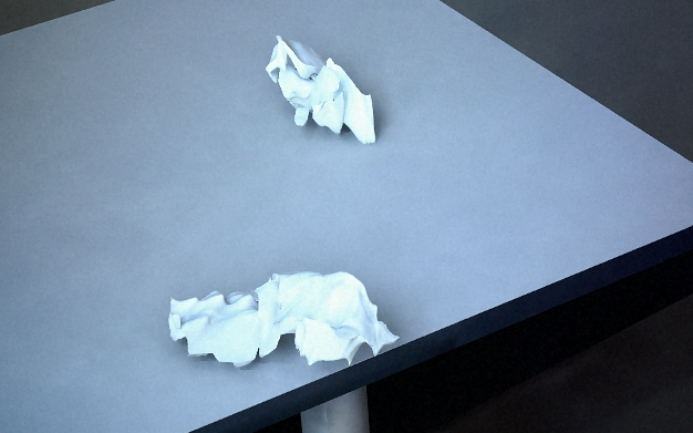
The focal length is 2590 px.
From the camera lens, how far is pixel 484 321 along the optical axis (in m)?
1.133

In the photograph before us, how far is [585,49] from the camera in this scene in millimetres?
2042

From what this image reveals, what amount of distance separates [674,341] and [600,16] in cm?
32.0

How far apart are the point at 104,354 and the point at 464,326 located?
15.7cm

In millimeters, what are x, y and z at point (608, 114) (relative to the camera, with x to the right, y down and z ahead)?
(129, -50, 1280)

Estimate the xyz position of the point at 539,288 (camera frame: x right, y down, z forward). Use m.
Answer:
(0.085, 0.032, 1.146)

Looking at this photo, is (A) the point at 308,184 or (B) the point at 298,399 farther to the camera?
(A) the point at 308,184

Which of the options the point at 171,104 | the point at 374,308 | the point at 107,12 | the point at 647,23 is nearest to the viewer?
the point at 374,308

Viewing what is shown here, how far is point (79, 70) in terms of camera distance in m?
1.322

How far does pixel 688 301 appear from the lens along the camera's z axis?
2253 mm

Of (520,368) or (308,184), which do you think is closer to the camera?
(308,184)

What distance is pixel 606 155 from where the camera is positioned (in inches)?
49.02

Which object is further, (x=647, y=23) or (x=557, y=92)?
(x=647, y=23)

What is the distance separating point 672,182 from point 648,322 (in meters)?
1.014

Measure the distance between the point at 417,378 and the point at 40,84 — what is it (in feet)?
2.660

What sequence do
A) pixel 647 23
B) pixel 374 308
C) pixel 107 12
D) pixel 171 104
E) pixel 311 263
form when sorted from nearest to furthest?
1. pixel 374 308
2. pixel 311 263
3. pixel 171 104
4. pixel 107 12
5. pixel 647 23

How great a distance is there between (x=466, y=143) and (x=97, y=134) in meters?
0.180

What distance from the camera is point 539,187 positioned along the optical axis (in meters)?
1.220

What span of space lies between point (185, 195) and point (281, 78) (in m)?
0.091

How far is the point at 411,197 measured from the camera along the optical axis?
1212mm

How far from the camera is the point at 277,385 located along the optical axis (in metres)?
1.082

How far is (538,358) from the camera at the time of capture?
2.162 meters

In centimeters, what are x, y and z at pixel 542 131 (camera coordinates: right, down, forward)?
(9.6, -4.2, 126.6)
